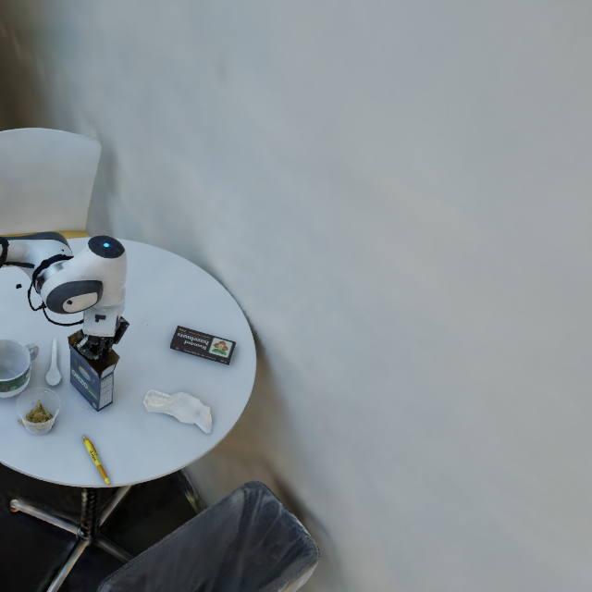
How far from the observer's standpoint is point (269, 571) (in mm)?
2475

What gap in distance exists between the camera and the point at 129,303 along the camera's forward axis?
229.6 centimetres

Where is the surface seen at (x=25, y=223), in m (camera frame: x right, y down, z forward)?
(-0.850, -0.228, 2.802)

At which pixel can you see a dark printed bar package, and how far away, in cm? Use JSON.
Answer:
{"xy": [208, 345], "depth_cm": 223.0}

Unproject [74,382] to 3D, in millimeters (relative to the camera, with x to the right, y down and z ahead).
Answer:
(-517, 202, 2080)

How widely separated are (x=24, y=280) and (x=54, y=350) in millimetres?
243

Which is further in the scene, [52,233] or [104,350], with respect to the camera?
[104,350]

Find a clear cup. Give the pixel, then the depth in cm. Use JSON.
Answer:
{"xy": [30, 401], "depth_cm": 199.7}

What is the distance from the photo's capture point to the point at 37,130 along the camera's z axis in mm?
2642

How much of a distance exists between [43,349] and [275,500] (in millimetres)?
715

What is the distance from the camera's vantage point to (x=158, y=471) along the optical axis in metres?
1.991

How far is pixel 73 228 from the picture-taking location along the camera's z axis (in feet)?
9.341

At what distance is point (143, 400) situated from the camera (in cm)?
210.8

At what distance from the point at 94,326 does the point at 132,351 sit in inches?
16.68

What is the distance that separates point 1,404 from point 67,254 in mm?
487

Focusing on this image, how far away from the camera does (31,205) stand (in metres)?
2.775

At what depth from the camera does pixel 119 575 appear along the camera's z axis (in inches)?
84.10

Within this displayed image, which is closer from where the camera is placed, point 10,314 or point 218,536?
point 10,314

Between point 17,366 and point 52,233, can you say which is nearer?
point 52,233
